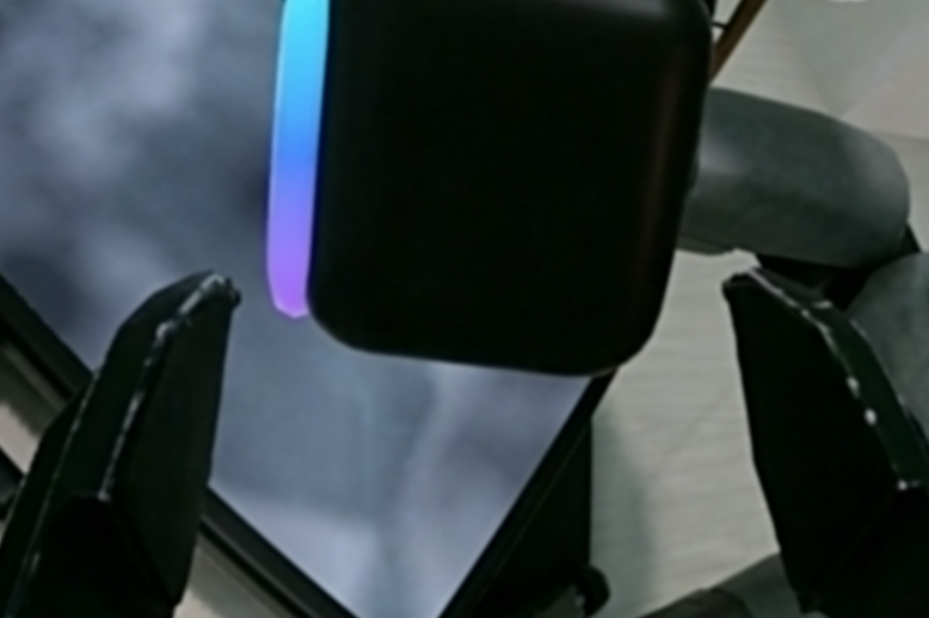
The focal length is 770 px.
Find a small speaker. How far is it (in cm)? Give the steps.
Location: (422, 136)
Opposite edges: (274, 122), (692, 173)
Apparent size = √((692 − 274)² + (173 − 122)²) = 421 px
True size ≈ 7.0 cm
Distance = focal length × true size / apparent size = 770 × 7.0 / 421 = 12.8 cm
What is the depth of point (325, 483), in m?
0.239
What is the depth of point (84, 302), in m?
0.237
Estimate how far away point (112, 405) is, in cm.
8.2
